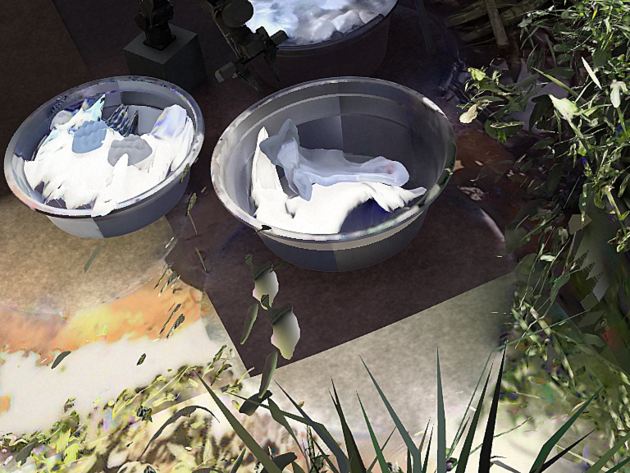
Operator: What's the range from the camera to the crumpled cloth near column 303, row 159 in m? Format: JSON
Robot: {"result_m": 3.81}
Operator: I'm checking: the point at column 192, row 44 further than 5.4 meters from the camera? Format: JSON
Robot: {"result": false}
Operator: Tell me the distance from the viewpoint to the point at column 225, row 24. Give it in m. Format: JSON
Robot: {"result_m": 3.70}
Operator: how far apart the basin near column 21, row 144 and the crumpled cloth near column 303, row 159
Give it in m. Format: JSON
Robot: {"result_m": 0.73}
